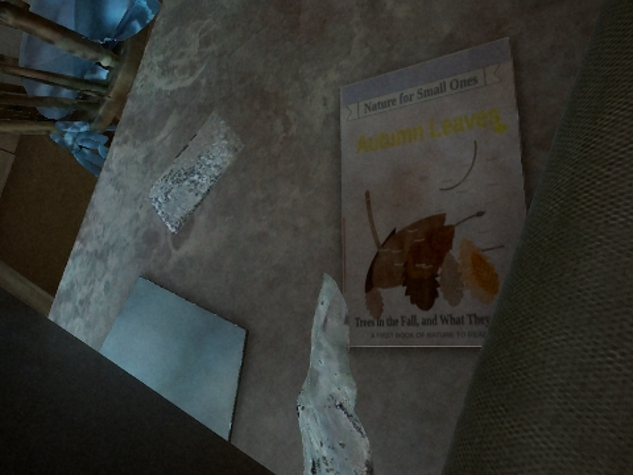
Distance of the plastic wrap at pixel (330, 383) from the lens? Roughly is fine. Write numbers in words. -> Forty-four centimetres
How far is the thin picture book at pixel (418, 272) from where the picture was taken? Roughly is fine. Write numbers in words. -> Forty-five centimetres
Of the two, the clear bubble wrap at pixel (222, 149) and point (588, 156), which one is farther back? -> The clear bubble wrap at pixel (222, 149)
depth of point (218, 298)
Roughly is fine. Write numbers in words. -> Fifty-six centimetres
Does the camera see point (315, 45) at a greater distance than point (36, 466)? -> Yes
